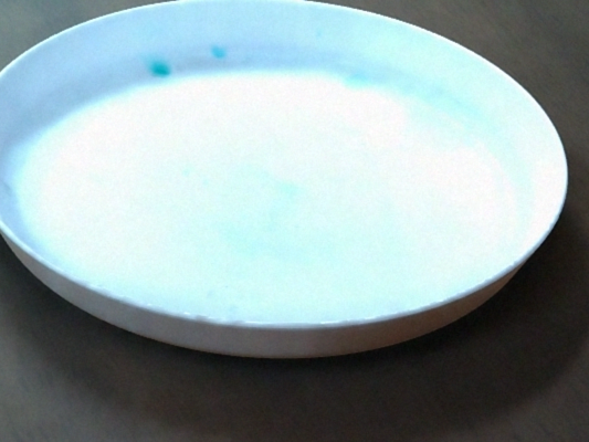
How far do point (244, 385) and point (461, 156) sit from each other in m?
0.134

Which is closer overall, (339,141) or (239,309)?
(239,309)

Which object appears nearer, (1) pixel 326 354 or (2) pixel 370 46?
(1) pixel 326 354

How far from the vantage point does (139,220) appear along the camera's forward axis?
0.619 m

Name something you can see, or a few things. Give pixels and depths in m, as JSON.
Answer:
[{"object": "white plate", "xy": [217, 216], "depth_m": 0.623}]

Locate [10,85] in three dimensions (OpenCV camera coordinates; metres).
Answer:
(-0.091, -0.044, 0.651)

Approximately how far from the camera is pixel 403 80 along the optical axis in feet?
2.272

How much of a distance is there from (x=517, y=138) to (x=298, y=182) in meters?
0.074

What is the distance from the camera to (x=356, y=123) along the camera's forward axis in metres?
0.674

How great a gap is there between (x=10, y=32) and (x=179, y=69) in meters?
0.069

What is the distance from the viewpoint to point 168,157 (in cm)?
64.9

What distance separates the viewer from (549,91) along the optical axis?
2.334 ft

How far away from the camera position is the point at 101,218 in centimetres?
61.9

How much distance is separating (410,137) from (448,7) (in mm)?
105

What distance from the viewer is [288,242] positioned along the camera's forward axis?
0.614m

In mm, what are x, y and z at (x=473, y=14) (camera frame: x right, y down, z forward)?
(67, -77, 753)

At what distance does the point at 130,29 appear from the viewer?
68.8 cm
